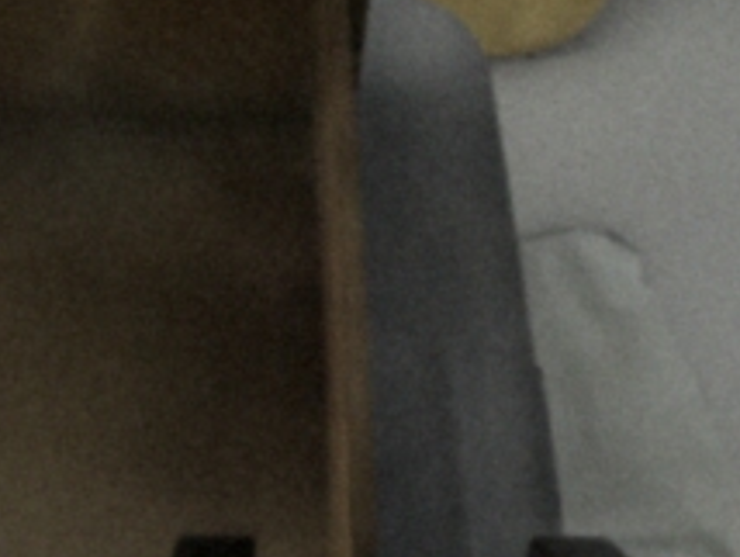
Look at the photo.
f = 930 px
Which is the closer of the two, the spot at pixel x=676, y=513 or the spot at pixel x=74, y=115?
Pretty sure it's the spot at pixel x=74, y=115.
How far into the scene is the spot at pixel x=485, y=91, counting from the camera?
6.5 inches from the camera.
Estimate how far the spot at pixel x=485, y=91 lies from the spot at pixel x=181, y=382 in the physical scene.
Looks like 2.9 inches.
Which of the spot at pixel x=181, y=382 and the spot at pixel x=651, y=185 is the camera farther from?
That's the spot at pixel x=651, y=185.
Is distance camera to the spot at pixel x=316, y=409 smaller than 8 inches? Write 1 for yes and 0 for no.
1
From this vantage point, how far off is the spot at pixel x=506, y=423?
Approximately 5.6 inches.
